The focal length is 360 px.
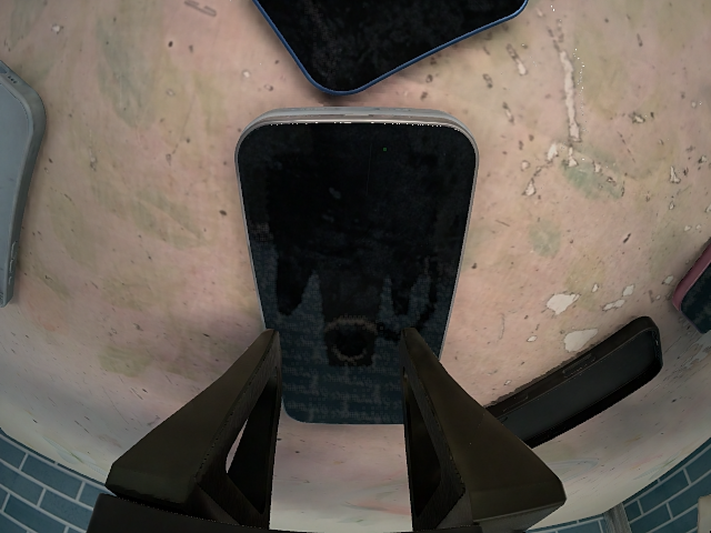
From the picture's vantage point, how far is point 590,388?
0.19 meters

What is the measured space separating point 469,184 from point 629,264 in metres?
0.10

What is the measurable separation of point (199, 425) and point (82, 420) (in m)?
0.30

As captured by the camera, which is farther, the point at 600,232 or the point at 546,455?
the point at 546,455

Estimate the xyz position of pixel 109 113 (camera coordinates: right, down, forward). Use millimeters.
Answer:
(-90, -56, 101)

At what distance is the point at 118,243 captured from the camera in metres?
0.13

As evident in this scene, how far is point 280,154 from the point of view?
0.10m

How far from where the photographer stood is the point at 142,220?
0.13m

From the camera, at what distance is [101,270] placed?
0.14 metres

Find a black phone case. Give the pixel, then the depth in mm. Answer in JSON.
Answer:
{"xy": [598, 384], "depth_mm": 186}

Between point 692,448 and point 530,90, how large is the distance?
610 mm

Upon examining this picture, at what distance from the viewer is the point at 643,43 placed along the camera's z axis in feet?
0.27

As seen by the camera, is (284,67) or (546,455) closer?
(284,67)

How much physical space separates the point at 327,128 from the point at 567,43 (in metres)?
0.08

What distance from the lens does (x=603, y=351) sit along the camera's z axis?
0.15 metres

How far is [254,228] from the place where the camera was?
0.360 feet

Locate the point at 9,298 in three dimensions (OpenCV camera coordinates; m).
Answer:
(-0.211, 0.019, 0.146)

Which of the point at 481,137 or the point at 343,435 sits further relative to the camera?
the point at 343,435
